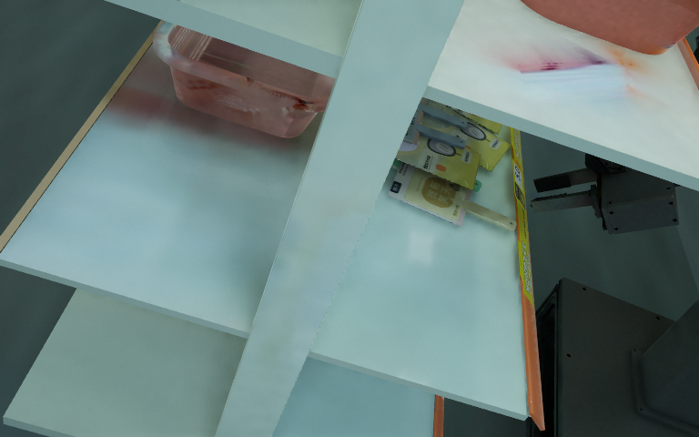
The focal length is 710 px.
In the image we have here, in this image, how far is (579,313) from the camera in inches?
67.26

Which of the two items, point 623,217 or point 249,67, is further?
point 249,67

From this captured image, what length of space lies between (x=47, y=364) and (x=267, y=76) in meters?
0.554

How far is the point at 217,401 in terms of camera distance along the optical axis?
1089 millimetres

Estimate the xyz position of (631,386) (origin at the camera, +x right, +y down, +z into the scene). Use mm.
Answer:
(632, 377, 1586)

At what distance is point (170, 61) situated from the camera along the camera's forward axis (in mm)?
950

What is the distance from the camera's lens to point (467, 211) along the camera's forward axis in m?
1.046

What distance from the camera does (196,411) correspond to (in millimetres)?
1066

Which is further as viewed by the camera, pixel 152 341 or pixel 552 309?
pixel 552 309

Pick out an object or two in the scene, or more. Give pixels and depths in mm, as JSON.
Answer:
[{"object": "packaged hand mirror", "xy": [451, 165], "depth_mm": 1085}]

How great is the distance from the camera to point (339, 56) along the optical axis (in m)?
0.549

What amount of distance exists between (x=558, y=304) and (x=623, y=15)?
46.01 inches

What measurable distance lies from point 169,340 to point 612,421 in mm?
946

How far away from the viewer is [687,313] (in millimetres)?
1514

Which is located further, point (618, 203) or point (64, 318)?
point (64, 318)

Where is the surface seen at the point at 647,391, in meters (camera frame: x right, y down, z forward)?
(0.653, 0.380, 1.549)

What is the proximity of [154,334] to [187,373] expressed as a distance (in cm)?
8.9

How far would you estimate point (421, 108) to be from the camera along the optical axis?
1.192 metres
